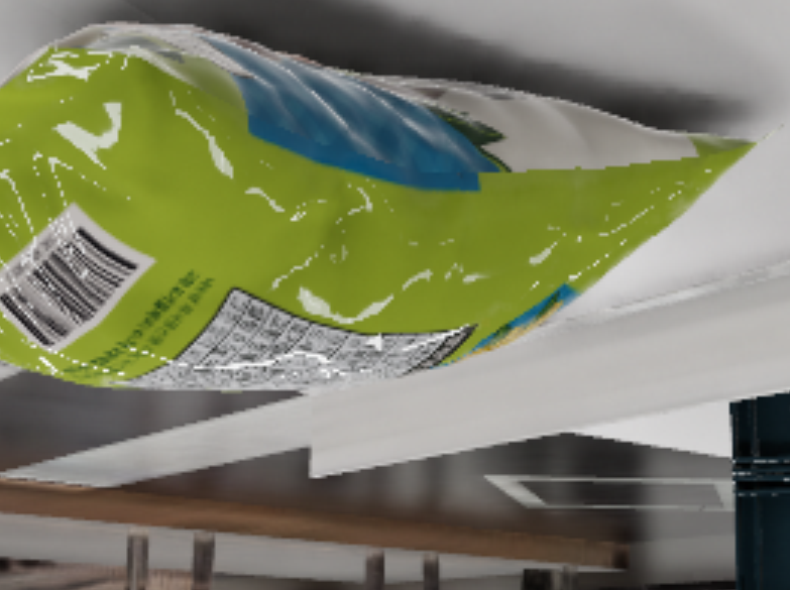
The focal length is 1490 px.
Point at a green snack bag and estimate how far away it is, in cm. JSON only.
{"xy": [207, 192], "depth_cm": 28.0}
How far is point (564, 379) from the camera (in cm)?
63.4
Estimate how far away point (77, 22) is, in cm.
35.5
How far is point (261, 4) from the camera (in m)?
0.344
